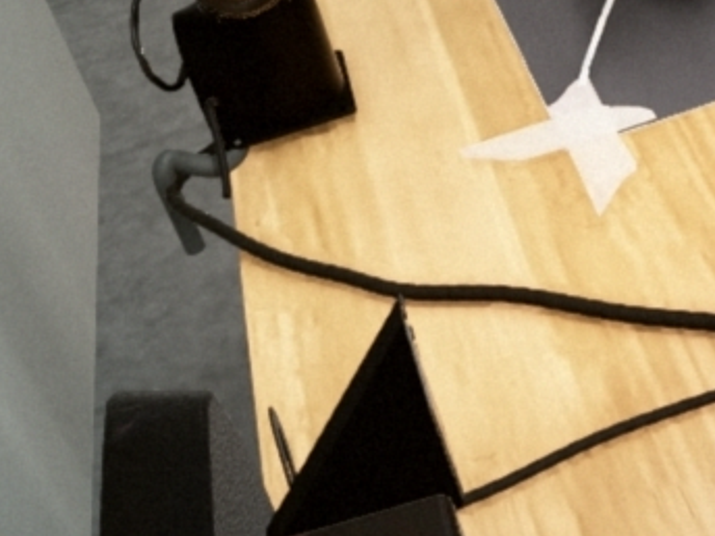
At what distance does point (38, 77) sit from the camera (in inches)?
85.88

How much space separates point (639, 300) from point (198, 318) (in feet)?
4.362

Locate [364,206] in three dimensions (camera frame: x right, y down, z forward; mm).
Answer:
(4, -36, 884)

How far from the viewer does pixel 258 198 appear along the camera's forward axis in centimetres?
92.1

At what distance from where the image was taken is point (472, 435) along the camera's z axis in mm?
724

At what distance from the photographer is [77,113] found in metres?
2.367

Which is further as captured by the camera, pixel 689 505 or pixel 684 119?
pixel 684 119

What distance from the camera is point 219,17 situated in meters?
0.899

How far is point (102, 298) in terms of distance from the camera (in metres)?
2.137

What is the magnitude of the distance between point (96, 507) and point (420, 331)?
1.121 m

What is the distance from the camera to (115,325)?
81.97 inches

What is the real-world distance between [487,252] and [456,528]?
0.929 ft

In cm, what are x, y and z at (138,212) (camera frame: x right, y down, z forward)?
(-33.6, -8.4, 227.5)

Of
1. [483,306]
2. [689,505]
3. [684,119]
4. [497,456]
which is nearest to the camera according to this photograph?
[689,505]

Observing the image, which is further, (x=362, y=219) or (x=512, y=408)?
(x=362, y=219)

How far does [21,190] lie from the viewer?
192.2 cm

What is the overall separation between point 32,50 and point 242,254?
141.0cm

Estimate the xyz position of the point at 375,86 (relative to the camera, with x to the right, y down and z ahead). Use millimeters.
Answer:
(12, -120, 979)

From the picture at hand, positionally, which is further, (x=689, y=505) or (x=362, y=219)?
(x=362, y=219)

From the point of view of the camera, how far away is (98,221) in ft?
7.507

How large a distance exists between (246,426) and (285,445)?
121.5cm

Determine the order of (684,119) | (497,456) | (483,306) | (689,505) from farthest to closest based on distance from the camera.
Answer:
(684,119)
(483,306)
(497,456)
(689,505)

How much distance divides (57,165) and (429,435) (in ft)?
5.309
